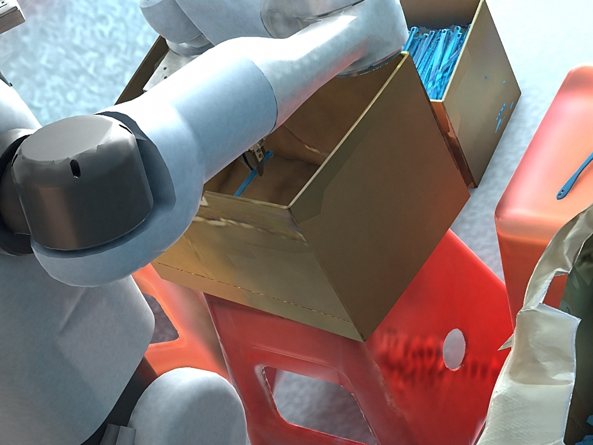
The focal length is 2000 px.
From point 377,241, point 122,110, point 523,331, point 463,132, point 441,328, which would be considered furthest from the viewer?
point 463,132

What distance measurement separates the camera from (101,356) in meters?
1.813

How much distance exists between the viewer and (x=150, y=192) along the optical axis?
5.227 feet

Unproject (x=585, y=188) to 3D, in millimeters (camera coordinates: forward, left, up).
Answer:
(2095, -302, 36)

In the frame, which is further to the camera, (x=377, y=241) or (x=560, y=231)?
(x=377, y=241)

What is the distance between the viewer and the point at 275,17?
1866 mm

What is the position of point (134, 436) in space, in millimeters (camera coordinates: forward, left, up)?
(1848, 150, -197)

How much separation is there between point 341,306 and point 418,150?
189 mm

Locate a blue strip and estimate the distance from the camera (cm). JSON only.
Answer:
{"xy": [568, 186], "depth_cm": 210.1}

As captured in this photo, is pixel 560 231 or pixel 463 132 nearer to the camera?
pixel 560 231

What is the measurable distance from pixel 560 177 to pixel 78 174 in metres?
0.735

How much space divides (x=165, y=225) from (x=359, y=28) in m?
0.287

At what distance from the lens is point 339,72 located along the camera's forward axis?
1748 mm

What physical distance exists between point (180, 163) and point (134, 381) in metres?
0.371

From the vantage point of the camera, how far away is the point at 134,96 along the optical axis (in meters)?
2.286

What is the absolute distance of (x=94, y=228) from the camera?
1.549 m

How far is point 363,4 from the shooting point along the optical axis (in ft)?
5.784

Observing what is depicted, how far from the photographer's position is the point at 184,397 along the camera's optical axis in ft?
6.083
